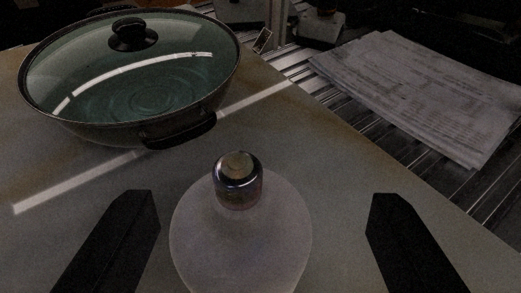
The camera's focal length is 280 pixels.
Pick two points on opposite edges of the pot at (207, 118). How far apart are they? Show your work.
Real span ≈ 27.0 cm
Opposite edges: (19, 66), (231, 85)
Span in the image = √((231 − 19)² + (85 − 66)²) = 213 px
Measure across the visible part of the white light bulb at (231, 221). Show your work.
Real span ≈ 9.0 cm
Opposite edges: (170, 221), (310, 221)
Span in the image = 310 − 170 = 140 px
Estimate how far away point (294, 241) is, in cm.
16.8
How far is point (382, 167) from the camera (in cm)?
35.8
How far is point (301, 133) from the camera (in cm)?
39.3
